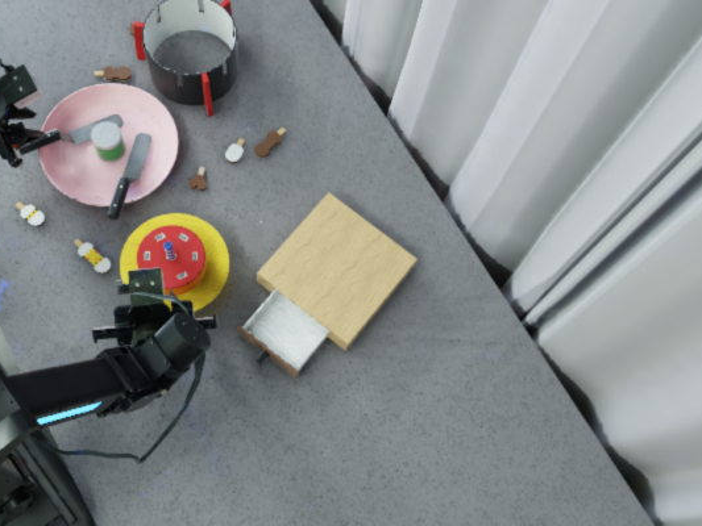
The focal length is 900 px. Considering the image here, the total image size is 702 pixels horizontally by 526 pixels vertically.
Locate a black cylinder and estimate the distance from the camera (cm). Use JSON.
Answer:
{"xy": [145, 33], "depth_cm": 150.5}

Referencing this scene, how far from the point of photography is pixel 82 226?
147.7cm

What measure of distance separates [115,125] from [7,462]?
2.019 ft

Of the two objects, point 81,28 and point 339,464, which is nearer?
point 339,464

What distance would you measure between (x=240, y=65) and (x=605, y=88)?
752mm

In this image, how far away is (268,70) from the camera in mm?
1609

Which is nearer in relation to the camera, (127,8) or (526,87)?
(526,87)

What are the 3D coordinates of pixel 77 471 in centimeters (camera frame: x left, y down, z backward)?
(41.0, 31.3, -134.8)

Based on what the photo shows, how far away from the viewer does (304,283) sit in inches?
56.41

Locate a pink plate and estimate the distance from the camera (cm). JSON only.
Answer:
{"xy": [79, 159], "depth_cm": 151.0}

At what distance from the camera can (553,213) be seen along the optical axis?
139.3 centimetres

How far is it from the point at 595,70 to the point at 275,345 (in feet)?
2.158

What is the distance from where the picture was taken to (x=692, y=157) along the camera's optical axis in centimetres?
95.9

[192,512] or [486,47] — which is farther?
[192,512]

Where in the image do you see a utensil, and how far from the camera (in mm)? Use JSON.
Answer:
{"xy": [136, 153], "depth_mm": 1519}

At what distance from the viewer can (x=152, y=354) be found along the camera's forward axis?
1.134m

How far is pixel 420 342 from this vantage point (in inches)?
57.77

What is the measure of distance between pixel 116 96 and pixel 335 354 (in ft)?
1.911

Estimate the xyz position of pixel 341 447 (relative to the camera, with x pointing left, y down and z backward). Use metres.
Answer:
(0.014, 0.287, -1.398)

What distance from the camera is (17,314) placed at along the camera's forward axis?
1418 mm
